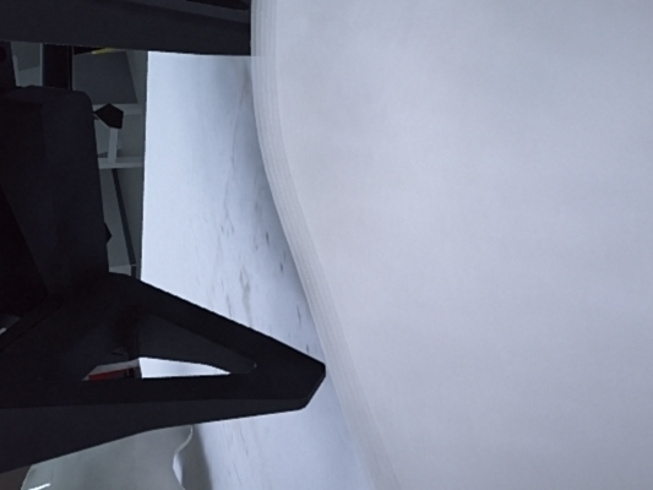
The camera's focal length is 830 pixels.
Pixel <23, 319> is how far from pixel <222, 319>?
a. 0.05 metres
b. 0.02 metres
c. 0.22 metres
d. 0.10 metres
a. 0.05 metres

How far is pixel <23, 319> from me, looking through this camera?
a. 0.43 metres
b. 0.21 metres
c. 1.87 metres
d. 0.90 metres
b. 0.21 metres

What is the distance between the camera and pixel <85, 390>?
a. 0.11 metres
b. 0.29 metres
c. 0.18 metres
c. 0.18 metres

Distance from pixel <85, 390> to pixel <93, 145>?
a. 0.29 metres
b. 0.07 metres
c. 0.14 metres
b. 0.07 metres

